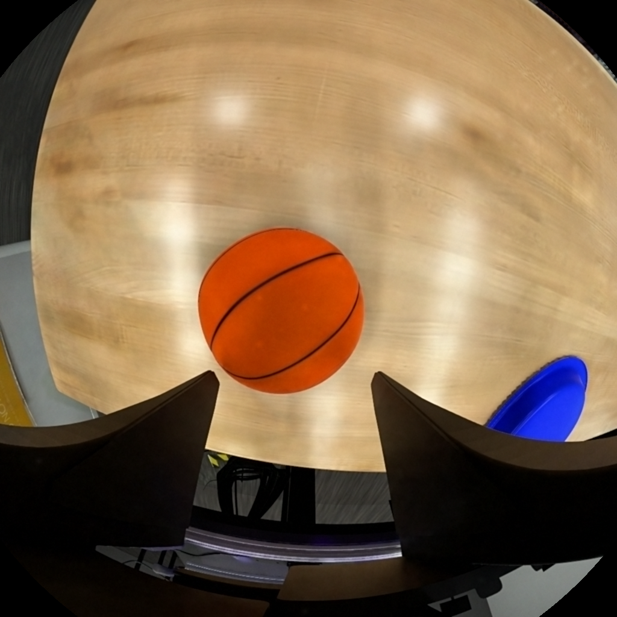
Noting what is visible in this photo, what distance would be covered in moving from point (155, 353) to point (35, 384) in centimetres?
127.8

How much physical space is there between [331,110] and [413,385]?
220 millimetres

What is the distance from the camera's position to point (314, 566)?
6.1 cm

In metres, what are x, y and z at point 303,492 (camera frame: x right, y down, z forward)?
(-0.011, 0.459, 0.552)

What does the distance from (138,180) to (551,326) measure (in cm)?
39.3

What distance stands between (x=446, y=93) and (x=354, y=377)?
9.26 inches

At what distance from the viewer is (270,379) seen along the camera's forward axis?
0.109m

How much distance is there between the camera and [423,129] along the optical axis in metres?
0.143

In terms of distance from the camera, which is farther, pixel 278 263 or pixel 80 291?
pixel 80 291

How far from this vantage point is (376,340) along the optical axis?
7.63 inches

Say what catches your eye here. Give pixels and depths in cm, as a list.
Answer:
- orange ball (288, 280): 10.2 cm

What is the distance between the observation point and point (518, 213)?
15.9 centimetres

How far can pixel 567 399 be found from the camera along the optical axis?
0.634 ft

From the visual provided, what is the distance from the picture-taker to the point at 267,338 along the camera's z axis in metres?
0.099

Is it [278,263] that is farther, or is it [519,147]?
[519,147]

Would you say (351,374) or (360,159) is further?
(351,374)

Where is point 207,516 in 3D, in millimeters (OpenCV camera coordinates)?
(-177, 366, 342)

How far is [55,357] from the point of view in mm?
209
